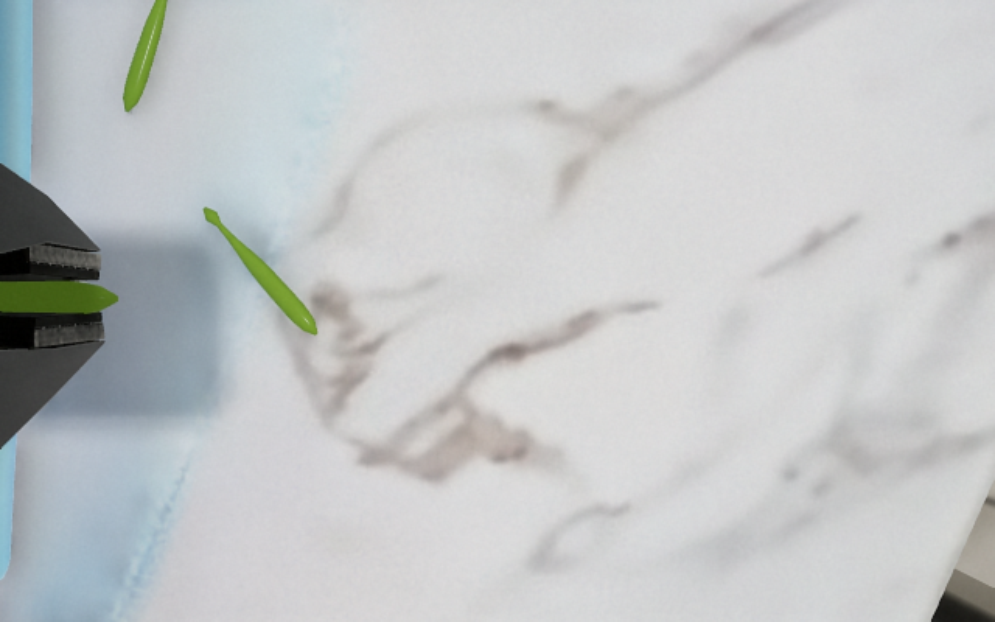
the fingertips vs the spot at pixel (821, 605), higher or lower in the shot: higher
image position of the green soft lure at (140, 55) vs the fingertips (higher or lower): higher
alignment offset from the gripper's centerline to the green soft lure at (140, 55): left 21 millimetres; up 64 millimetres
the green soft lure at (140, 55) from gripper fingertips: 112 millimetres
